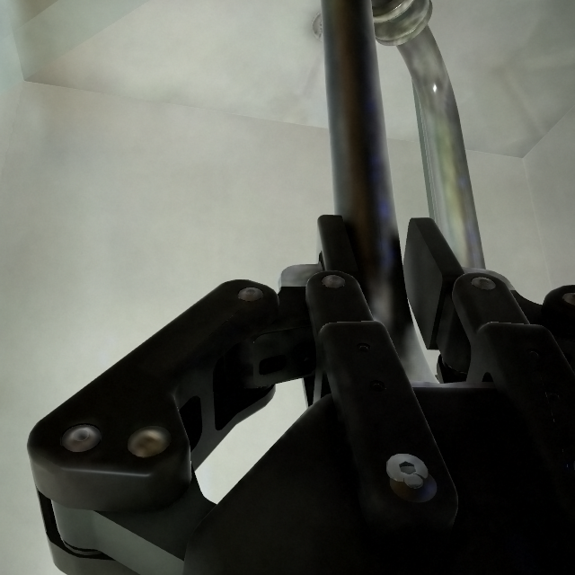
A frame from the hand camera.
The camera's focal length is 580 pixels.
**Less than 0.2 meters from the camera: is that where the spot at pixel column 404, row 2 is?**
No

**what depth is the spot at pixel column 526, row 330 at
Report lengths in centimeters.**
About 10.4 centimeters

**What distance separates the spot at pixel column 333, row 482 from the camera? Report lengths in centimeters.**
About 8.2 centimeters

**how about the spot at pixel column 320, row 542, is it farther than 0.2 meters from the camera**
No

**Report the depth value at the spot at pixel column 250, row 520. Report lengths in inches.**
About 3.0 inches

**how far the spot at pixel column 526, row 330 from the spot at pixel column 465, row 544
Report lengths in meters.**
About 0.044 meters

